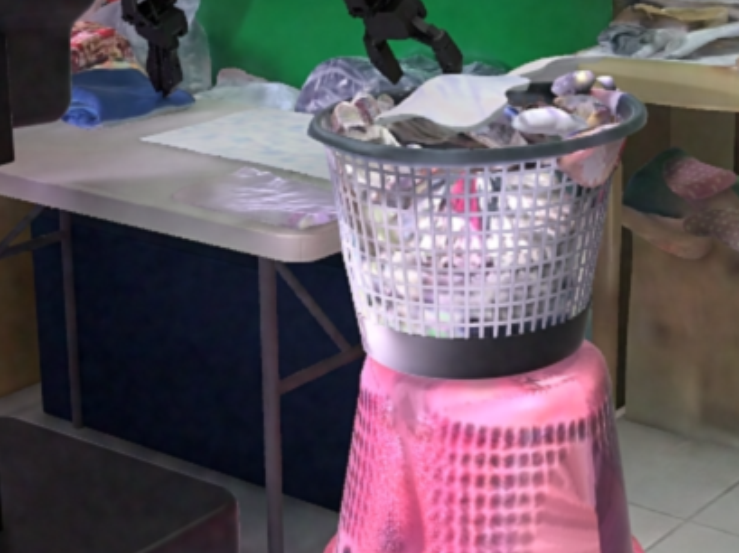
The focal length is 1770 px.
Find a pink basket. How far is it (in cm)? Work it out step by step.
Position in the image: (506, 537)
Endpoints: (341, 511), (626, 490)
Size in pixels = √((626 - 341)² + (511 - 490)²) = 286 px
True size ≈ 39.3 cm
Depth = focal length × true size / size in pixels = 1770 × 39.3 / 286 = 243.2 cm
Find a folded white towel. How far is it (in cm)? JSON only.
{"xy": [275, 205], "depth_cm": 264.4}
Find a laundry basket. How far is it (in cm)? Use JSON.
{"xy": [421, 360], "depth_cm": 231.2}
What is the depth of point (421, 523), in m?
2.344
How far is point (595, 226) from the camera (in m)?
2.334
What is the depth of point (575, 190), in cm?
225.6
